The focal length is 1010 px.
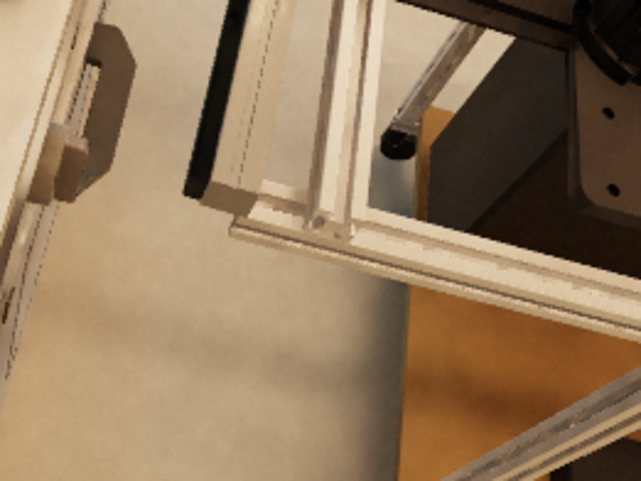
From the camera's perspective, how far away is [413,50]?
1218 millimetres

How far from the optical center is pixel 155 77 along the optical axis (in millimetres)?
1081

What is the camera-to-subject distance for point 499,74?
90.2cm

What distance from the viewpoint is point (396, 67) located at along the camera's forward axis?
3.926 feet

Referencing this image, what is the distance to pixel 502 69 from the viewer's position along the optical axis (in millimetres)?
899

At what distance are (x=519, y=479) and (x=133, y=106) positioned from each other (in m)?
0.595

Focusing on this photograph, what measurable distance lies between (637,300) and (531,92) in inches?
15.74

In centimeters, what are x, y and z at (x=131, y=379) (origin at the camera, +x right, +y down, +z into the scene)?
(-17.4, 12.7, 92.2)

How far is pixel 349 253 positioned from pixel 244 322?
0.569m

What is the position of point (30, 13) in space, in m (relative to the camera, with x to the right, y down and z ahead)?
(-0.125, -0.098, 0.427)

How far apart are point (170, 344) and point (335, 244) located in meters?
0.565

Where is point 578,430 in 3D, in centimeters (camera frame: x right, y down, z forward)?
(14.1, 10.4, 56.9)

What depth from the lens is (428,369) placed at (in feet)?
3.037

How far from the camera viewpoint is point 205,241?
1.010 meters

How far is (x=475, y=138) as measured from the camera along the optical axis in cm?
92.1

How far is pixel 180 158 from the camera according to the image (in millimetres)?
1045
